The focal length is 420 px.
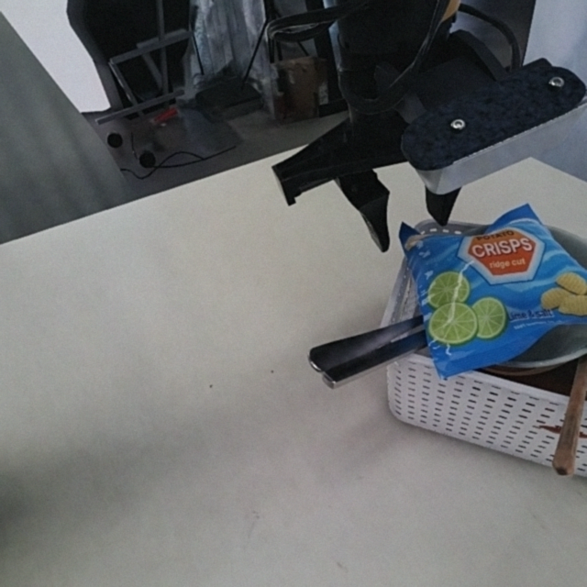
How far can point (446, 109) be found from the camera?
180mm

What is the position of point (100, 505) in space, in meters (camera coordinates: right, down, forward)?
(-0.136, 0.149, 0.296)

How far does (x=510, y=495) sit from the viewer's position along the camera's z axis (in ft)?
0.907

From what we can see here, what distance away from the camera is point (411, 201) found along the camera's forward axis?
1.739 ft

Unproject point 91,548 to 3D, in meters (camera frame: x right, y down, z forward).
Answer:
(-0.133, 0.168, 0.277)

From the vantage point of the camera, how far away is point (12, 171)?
3.223ft

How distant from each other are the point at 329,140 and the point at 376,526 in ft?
0.818

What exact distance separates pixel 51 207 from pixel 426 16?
3.762ft

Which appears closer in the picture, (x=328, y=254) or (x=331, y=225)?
(x=328, y=254)

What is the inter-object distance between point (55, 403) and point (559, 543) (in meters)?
0.385

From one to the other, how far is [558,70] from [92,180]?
3.918 ft

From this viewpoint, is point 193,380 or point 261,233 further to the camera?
point 261,233

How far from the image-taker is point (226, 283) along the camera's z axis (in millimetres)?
450

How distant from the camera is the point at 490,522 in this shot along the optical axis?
0.266 m

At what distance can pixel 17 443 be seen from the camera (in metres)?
0.336

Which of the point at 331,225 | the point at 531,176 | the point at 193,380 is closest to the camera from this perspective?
the point at 193,380

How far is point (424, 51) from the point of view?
0.171 metres
